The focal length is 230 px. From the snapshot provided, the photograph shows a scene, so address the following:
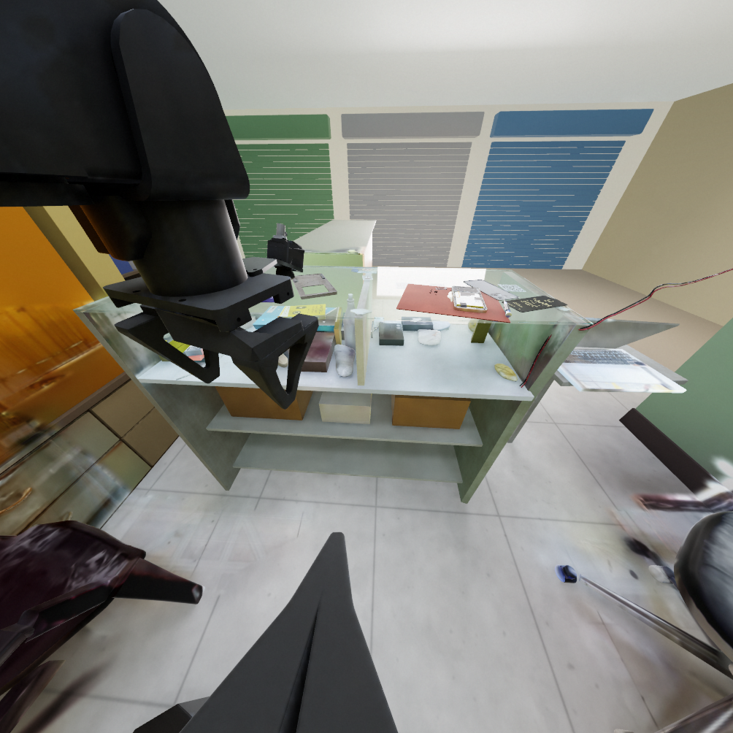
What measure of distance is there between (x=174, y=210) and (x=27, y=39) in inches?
1.93

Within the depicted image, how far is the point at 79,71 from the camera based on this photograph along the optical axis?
75 mm

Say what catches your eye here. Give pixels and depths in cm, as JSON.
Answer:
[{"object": "black screen guard card", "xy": [520, 306], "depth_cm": 58.3}, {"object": "red mat", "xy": [411, 298], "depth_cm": 62.1}, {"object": "silver laptop", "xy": [607, 366], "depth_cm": 81.2}, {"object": "grey perforated tray", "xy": [318, 278], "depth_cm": 74.9}]

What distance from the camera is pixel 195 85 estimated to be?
97 mm

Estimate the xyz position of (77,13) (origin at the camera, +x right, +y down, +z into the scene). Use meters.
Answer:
(-0.093, -0.114, 0.072)

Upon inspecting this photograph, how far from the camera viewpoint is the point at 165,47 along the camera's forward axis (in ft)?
0.28

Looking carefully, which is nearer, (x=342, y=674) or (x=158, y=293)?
(x=342, y=674)

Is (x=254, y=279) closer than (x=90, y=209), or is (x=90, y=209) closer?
(x=90, y=209)

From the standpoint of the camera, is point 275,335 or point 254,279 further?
point 254,279

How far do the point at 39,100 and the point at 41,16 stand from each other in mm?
23

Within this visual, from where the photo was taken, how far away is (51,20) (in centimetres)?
6.8

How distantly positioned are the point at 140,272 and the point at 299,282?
2.092 feet

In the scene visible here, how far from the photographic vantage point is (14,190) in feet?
0.24

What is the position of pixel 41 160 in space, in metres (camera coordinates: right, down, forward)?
(-0.104, -0.067, 0.072)

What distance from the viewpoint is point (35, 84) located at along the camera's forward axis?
0.224 ft

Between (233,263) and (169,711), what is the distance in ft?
3.54

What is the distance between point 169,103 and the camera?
9.1 centimetres

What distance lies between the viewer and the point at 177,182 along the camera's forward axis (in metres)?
0.10
